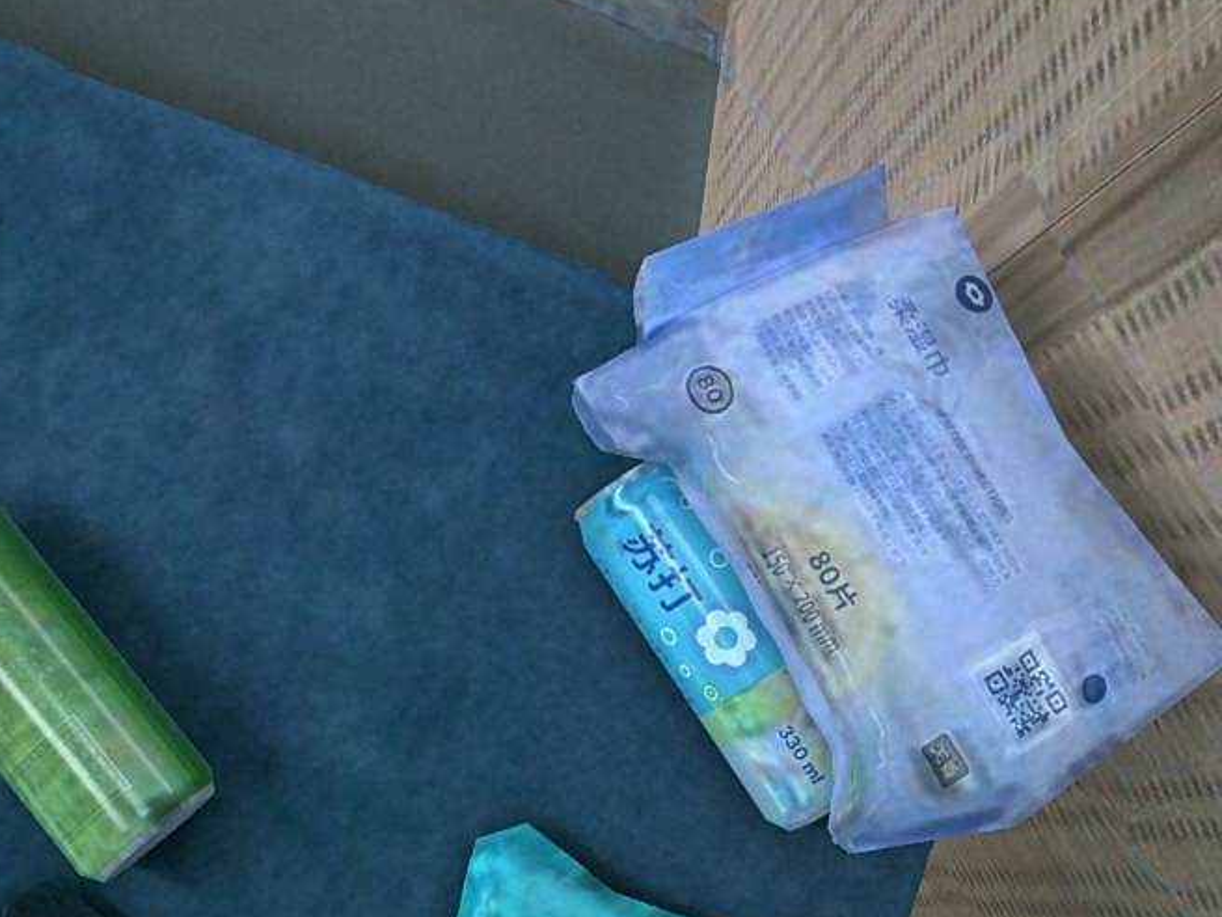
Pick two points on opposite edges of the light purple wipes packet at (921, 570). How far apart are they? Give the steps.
True size: about 24.0 cm
Edges: (707, 233), (1061, 790)
Size in pixels = sqrt((1061 - 707)^2 + (790 - 233)^2) = 660 px
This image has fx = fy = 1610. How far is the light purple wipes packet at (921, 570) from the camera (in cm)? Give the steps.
Distance from the camera = focal length * true size / size in pixels = 1610 * 24.0 / 660 = 58.5 cm
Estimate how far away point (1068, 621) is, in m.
0.586
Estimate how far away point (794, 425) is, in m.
0.582
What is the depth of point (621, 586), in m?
0.615
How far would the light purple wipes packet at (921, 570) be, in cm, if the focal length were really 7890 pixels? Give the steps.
Distance from the camera = focal length * true size / size in pixels = 7890 * 24.0 / 660 = 286.9 cm
